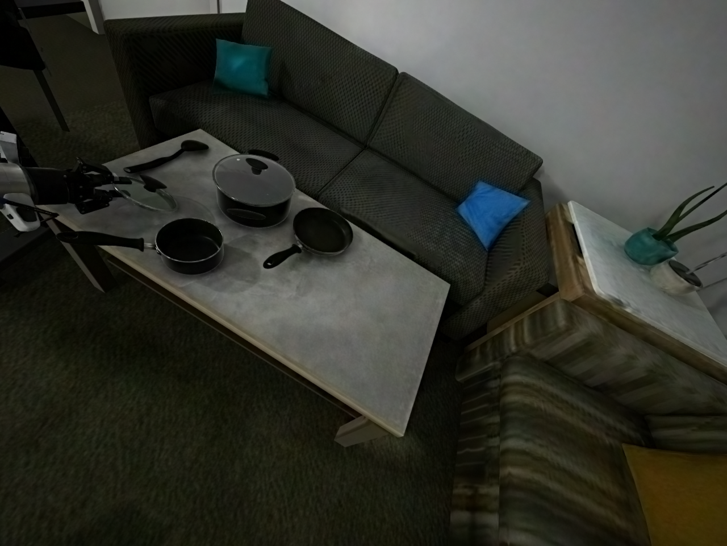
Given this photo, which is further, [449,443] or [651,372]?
[449,443]

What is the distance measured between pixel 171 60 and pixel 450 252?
1.434 m

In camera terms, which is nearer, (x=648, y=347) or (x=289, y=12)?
(x=648, y=347)

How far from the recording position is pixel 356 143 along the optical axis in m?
1.478

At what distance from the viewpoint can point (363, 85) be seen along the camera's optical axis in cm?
134.9

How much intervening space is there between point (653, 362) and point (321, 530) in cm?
116.7

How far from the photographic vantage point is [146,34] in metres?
1.038

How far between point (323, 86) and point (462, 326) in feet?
4.469

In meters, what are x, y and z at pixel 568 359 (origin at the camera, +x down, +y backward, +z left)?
(0.299, -0.957, -0.707)

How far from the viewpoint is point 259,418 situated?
3.195 feet

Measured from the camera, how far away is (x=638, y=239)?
109.9 cm

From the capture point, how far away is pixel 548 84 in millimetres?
1250

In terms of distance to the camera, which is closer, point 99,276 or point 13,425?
point 13,425

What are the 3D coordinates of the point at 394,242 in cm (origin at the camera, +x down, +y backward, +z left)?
(-12.9, -115.3, -12.9)

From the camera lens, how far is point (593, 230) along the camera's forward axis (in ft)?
3.902

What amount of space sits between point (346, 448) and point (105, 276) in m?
1.065

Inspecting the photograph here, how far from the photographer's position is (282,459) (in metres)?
0.931
